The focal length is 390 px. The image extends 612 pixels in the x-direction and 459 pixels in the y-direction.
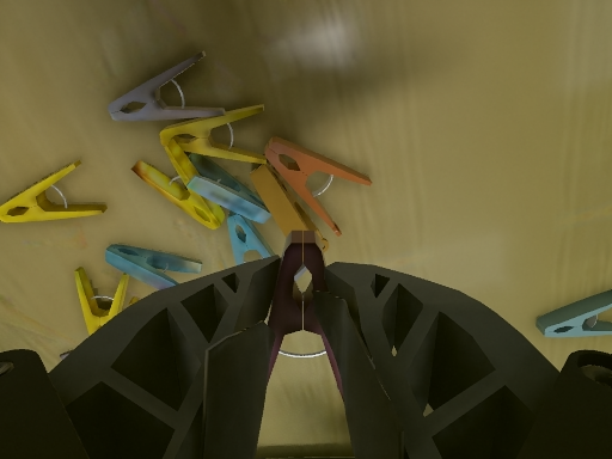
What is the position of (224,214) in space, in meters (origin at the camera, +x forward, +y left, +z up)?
(0.229, 0.048, 0.009)

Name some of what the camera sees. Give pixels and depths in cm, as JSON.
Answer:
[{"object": "pale blue clothespin", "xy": [575, 312], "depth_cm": 28.2}, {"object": "orange clothespin", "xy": [300, 172], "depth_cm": 21.1}, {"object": "grey clothespin", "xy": [148, 89], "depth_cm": 18.8}, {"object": "light blue clothespin", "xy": [237, 200], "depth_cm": 20.9}, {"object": "yellow clothespin", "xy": [201, 133], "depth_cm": 20.0}]

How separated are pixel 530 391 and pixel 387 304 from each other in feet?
0.09

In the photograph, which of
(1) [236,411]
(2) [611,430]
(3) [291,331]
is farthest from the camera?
(3) [291,331]

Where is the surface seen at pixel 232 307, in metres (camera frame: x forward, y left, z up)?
(0.066, 0.012, -0.013)

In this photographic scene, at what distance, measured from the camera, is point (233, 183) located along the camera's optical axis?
21.9 centimetres

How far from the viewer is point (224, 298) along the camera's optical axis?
0.07m

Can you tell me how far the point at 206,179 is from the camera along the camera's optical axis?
193 mm

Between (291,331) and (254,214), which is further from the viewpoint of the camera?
(254,214)

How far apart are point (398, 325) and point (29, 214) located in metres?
0.22

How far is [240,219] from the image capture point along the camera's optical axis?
22.6 centimetres

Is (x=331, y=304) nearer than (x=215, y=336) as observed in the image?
No

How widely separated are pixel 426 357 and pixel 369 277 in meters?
0.02

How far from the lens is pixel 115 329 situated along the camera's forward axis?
0.06 metres

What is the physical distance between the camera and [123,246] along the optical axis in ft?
0.78

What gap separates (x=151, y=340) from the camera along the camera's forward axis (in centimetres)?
6.3

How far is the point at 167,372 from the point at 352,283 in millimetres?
38

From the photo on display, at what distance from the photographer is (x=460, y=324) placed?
60 mm
